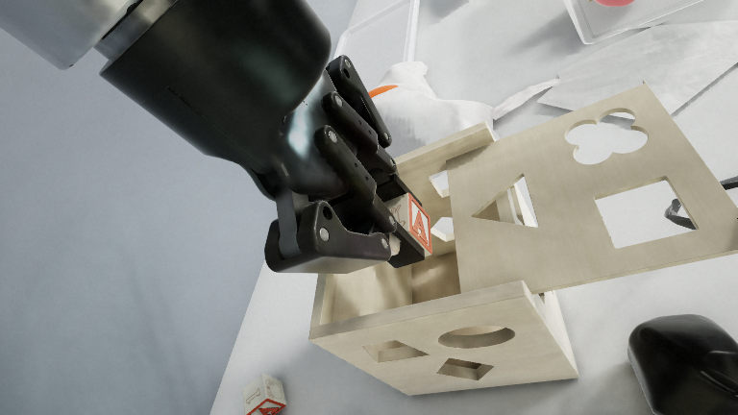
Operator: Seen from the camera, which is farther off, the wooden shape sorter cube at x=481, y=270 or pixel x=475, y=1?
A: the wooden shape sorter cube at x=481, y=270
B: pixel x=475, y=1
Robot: B: pixel x=475, y=1
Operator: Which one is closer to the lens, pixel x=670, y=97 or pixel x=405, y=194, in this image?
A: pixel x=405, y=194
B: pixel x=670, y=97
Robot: A: pixel x=405, y=194
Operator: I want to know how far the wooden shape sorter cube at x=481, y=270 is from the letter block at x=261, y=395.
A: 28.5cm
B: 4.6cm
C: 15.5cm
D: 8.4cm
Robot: A: 28.5cm
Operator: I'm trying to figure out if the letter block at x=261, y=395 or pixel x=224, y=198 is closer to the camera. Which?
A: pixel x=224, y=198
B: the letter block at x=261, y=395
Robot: B: the letter block at x=261, y=395
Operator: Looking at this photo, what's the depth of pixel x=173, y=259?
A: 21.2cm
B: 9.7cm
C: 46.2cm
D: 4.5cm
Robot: C: 46.2cm
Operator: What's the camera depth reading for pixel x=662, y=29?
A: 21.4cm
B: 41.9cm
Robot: B: 41.9cm
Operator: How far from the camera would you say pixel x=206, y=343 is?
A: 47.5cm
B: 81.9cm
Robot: A: 47.5cm
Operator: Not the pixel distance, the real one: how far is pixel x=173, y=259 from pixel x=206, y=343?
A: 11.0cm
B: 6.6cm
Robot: A: 11.0cm
